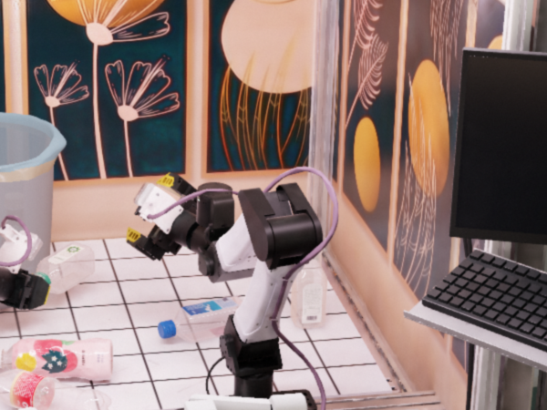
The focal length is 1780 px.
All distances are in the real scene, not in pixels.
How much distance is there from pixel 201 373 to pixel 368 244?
49.6 centimetres

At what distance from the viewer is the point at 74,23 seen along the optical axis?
3.387 m

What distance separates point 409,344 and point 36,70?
902 mm

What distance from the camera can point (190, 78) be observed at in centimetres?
348.1

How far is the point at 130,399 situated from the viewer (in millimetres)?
2923

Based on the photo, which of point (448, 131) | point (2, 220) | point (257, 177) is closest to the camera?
point (448, 131)

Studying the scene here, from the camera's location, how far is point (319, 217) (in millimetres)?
3628

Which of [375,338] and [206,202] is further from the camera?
[375,338]

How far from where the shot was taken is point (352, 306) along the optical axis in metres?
3.412

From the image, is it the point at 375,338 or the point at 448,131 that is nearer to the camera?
the point at 448,131

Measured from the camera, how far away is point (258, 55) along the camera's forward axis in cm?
349.4

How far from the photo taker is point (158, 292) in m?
3.301

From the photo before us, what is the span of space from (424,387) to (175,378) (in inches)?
16.74

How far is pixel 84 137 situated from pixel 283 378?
744mm

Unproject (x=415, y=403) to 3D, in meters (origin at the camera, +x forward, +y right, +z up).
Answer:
(2.942, 0.234, -0.327)

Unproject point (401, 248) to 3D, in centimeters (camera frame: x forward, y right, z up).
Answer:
(313.9, 22.5, -7.6)

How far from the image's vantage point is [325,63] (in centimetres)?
350.2
